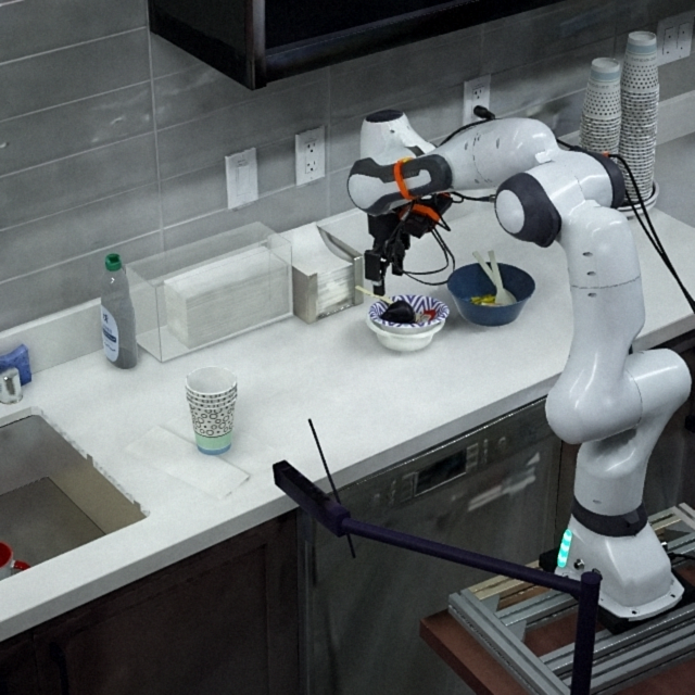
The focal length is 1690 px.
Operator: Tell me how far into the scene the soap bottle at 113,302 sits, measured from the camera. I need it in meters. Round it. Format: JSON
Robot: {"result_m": 3.1}
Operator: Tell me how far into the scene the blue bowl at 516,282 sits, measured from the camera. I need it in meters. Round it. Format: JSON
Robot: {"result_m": 3.4}
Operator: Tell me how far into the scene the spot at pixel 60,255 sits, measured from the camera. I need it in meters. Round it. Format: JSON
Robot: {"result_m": 3.1}
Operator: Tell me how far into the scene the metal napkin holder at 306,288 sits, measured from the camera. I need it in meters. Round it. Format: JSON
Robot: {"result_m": 3.3}
